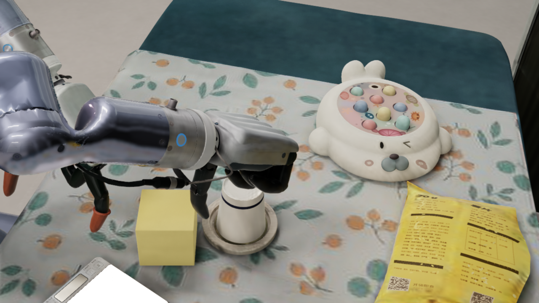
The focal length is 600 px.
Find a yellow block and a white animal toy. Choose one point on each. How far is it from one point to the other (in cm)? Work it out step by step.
Yellow block: pixel (169, 220), depth ~ 73.5 cm
White animal toy: pixel (378, 135), depth ~ 91.7 cm
Difference in the image plane ~ 31.0 cm
Depth difference = 91.7 - 73.5 = 18.2 cm
Straight-line distance = sqrt(difference in the image plane**2 + depth difference**2) = sqrt(31.0**2 + 18.2**2) = 35.9 cm
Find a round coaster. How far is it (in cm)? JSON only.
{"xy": [269, 213], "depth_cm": 83.2}
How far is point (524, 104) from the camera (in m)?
1.42
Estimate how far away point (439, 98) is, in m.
1.08
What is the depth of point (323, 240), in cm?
81.7
